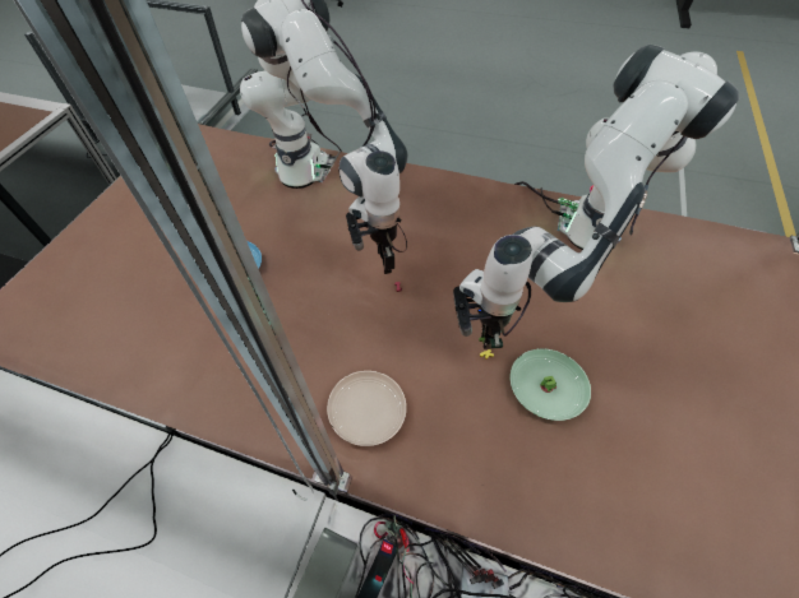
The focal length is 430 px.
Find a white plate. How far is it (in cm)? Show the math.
Location: (372, 421)
Endpoints: (327, 408), (405, 408)
Span in the image = 405 - 327 = 78 px
Actual span ≈ 19.9 cm
Depth = focal length * actual span / span in the image = 430 * 19.9 / 78 = 109.7 cm
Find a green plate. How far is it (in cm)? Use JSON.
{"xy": [534, 367], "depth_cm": 115.6}
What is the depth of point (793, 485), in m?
0.97
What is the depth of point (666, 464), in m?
1.01
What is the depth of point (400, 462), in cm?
103.0
